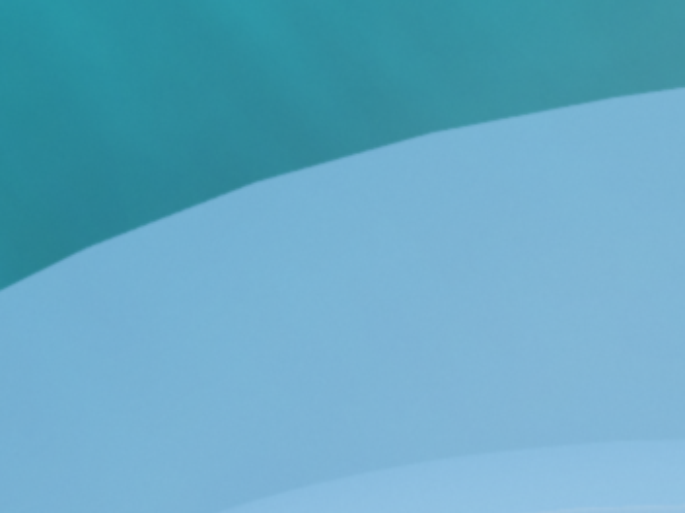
* **pixel (242, 30) depth (from camera):** 23 cm
* **pixel (150, 57) depth (from camera):** 23 cm
* **pixel (534, 12) depth (from camera):** 23 cm
